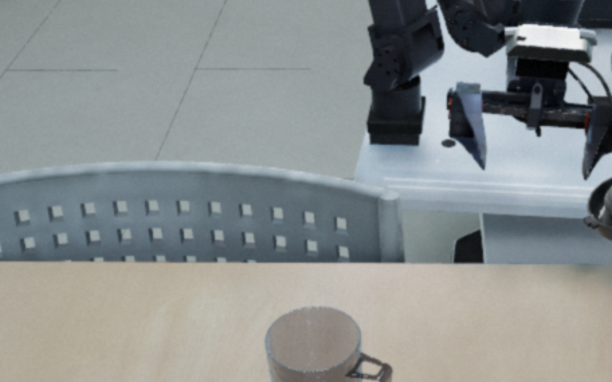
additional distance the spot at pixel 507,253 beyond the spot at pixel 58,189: 322 mm
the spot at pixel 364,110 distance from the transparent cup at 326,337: 1983 mm
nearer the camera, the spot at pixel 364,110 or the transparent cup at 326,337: The transparent cup at 326,337
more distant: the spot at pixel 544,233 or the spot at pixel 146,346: The spot at pixel 544,233
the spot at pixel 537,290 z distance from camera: 973 mm
